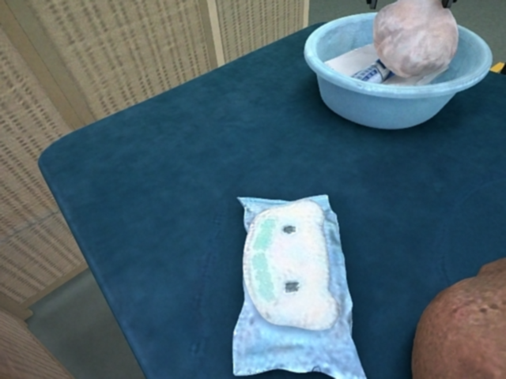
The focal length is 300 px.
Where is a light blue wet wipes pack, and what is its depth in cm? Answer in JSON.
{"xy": [284, 298], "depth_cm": 25.3}
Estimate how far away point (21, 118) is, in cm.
74.4
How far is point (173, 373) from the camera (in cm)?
27.1
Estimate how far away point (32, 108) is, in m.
0.75
